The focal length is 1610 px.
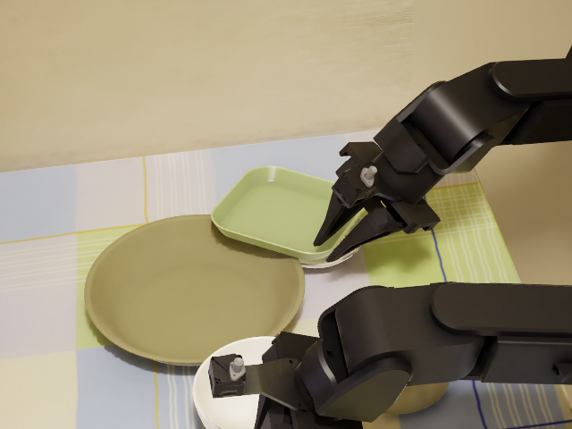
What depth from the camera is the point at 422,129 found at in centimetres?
146.2

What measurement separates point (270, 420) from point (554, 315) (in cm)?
24.3

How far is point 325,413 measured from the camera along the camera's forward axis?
125.0 cm

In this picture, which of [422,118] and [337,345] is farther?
[422,118]

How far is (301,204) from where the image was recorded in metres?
1.634

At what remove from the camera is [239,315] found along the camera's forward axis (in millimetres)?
1548

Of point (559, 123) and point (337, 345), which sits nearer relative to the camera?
point (337, 345)

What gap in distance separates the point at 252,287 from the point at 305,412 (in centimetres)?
32.1

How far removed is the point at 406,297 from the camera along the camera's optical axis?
1.237 metres

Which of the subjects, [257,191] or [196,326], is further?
[257,191]

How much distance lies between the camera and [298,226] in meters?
1.599

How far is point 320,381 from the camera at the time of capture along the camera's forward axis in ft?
4.094

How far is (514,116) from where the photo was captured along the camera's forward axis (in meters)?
1.471

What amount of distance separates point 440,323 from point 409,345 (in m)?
0.029

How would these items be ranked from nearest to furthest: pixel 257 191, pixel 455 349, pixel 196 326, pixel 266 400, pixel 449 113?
pixel 455 349
pixel 266 400
pixel 449 113
pixel 196 326
pixel 257 191

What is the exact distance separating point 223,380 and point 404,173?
1.059ft

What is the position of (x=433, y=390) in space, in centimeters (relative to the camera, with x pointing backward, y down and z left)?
(-143.4, 15.7, -13.1)

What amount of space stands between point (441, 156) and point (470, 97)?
0.206 feet

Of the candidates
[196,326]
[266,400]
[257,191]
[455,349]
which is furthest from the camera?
[257,191]

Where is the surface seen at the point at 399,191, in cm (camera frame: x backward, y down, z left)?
(-147.1, -2.1, -10.4)

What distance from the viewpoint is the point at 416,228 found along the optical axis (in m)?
1.469

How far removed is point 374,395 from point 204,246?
417 millimetres

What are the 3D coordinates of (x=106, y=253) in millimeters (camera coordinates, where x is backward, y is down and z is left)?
(-1571, 38, 175)
